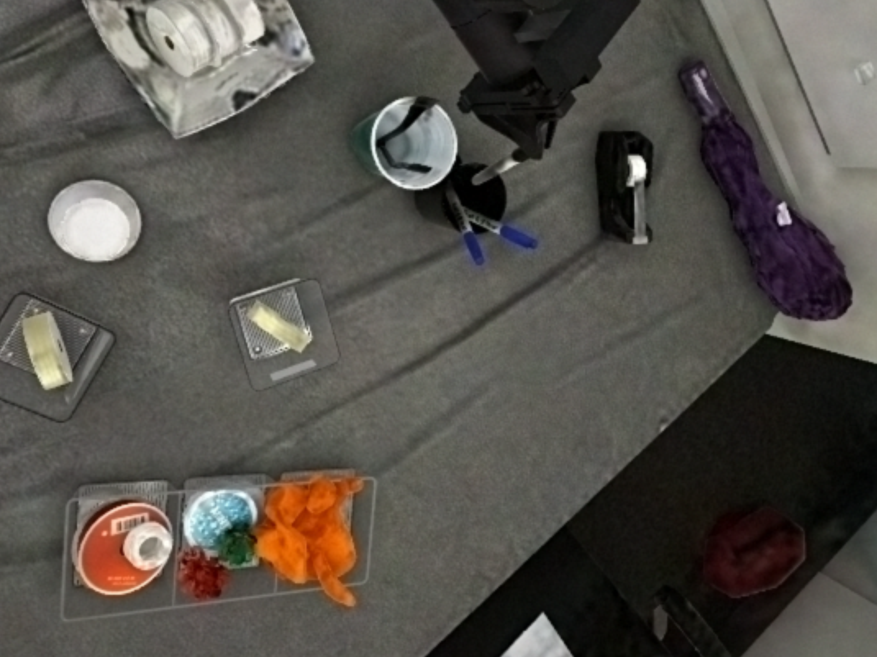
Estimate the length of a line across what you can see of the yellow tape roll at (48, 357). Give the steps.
Physical size ≈ 7.3 cm
Edges: (35, 316), (58, 386)
Apparent size = √((58 - 35)² + (386 - 316)²) = 74 px
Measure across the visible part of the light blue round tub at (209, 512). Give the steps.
Physical size ≈ 8.1 cm
Edges: (181, 525), (257, 519)
Apparent size = √((257 - 181)² + (525 - 519)²) = 76 px
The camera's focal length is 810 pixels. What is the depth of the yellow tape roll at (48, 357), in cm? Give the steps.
Depth = focal length × physical size / apparent size = 810 × 7.3 / 74 = 79.9 cm
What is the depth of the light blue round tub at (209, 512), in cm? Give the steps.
Depth = focal length × physical size / apparent size = 810 × 8.1 / 76 = 86.3 cm
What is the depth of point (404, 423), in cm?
104.0
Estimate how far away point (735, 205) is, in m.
1.197
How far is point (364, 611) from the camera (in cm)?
104.4
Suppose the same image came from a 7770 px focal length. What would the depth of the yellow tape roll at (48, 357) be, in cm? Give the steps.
Depth = focal length × physical size / apparent size = 7770 × 7.3 / 74 = 766.5 cm
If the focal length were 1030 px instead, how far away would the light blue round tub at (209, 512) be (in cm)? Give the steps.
Depth = focal length × physical size / apparent size = 1030 × 8.1 / 76 = 109.8 cm
